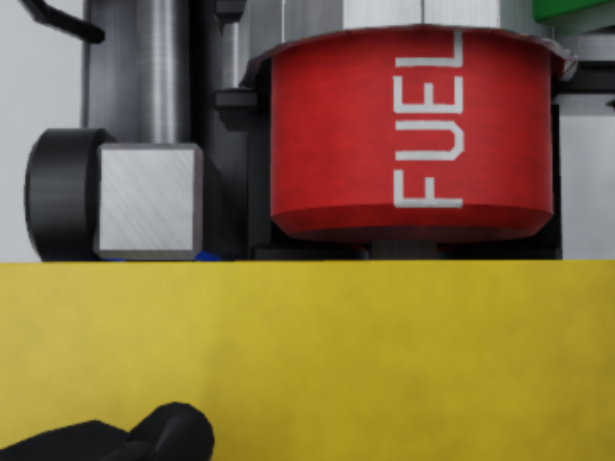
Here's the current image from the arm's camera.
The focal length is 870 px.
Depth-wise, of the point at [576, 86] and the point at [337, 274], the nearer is the point at [337, 274].
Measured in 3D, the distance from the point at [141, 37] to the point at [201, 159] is 4.7 centimetres.
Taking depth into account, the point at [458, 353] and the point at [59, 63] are 24.4 centimetres apart.
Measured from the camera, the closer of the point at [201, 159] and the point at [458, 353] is the point at [458, 353].
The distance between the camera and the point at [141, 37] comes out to 23.6 centimetres.
